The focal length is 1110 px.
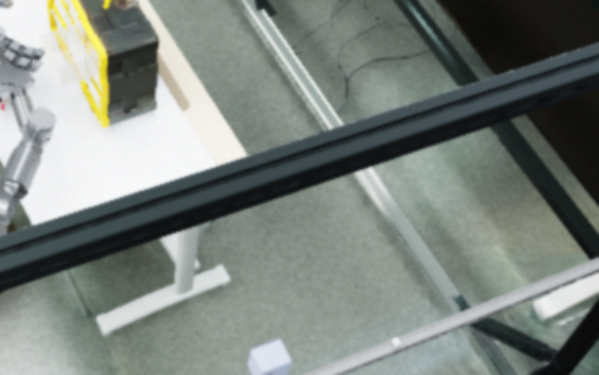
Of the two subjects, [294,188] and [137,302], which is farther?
[137,302]

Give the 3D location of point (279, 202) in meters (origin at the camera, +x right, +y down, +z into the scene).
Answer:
(-0.067, 0.052, 3.761)

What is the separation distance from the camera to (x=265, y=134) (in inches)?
153.93

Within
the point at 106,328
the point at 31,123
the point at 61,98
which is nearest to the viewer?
the point at 31,123

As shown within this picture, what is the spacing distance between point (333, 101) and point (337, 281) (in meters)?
0.739

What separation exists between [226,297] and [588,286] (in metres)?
1.188

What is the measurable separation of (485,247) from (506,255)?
0.075 m

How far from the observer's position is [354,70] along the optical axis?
13.319ft

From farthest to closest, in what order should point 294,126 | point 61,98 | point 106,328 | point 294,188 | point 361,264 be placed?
1. point 294,126
2. point 361,264
3. point 106,328
4. point 61,98
5. point 294,188

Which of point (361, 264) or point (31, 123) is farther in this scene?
point (361, 264)

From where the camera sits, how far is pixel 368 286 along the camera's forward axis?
142.94 inches

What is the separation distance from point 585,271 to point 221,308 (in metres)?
1.385

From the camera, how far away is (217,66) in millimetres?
4052

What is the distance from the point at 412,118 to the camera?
1522 mm

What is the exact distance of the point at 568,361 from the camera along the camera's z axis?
3.002m

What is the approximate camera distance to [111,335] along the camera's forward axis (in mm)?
3413

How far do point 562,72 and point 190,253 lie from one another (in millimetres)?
1844

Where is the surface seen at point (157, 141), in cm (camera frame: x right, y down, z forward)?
(-37.6, -12.3, 291.1)

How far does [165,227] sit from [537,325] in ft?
8.053

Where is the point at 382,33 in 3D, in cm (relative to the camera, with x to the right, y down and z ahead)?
(31.9, -59.2, 424.6)

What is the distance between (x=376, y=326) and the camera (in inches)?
139.91

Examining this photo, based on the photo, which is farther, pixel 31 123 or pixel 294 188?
pixel 31 123

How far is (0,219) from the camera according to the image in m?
2.498
